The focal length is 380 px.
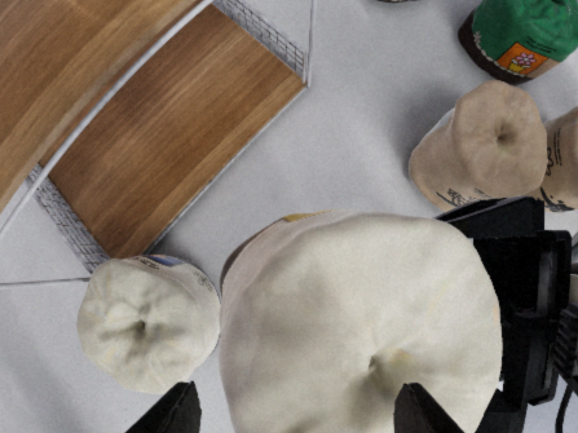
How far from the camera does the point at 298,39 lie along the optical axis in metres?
0.42

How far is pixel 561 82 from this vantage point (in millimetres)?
420

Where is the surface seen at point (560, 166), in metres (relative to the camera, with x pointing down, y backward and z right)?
(-0.048, -0.314, 0.272)

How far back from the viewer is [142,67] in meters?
0.41

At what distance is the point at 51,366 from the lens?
401 mm

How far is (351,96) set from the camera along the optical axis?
0.42 meters

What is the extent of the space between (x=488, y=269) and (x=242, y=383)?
0.558 ft

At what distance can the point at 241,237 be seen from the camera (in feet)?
1.34

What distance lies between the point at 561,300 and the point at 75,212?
0.46 meters

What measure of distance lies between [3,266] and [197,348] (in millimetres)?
332

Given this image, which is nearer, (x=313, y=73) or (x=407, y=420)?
(x=407, y=420)

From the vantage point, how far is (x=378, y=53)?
16.66 inches

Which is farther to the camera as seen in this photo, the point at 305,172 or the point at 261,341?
the point at 305,172

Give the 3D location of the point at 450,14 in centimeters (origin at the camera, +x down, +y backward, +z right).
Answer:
(-26.8, -42.7, 21.3)

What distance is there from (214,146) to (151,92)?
10.4 cm

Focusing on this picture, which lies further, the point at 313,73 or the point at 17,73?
the point at 313,73

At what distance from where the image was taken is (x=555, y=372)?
0.541 feet
